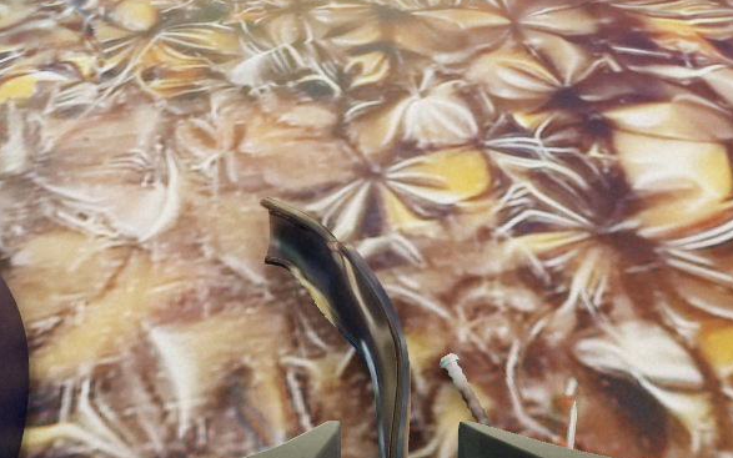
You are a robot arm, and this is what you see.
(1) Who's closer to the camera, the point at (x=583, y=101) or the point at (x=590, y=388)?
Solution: The point at (x=590, y=388).
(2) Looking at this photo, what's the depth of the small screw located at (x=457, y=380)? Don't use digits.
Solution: One hundred nineteen millimetres.
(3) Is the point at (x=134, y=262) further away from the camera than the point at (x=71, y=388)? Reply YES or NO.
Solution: YES.
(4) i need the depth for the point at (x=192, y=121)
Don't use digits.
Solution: One hundred seventy-six millimetres.
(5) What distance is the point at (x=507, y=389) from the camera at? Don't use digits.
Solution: One hundred twenty-two millimetres.
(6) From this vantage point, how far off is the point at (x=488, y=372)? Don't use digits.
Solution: One hundred twenty-five millimetres.
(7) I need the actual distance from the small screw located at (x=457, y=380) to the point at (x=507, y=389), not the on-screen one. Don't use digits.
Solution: Fifteen millimetres.
